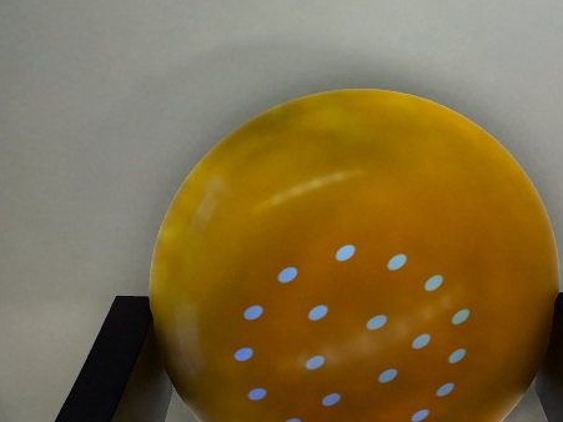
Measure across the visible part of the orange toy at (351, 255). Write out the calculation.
True size ≈ 6.6 cm
Endpoints: (152, 255), (557, 255)
Size in pixels = 557 − 152 = 405 px
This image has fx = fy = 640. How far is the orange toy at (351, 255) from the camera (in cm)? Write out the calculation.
Distance = focal length × true size ÷ size in pixels = 640 × 6.6 ÷ 405 = 10.4 cm
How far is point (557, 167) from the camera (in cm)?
12.4
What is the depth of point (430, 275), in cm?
9.6
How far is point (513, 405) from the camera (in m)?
0.111
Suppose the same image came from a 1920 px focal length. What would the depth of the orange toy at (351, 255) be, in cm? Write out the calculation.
Distance = focal length × true size ÷ size in pixels = 1920 × 6.6 ÷ 405 = 31.3 cm
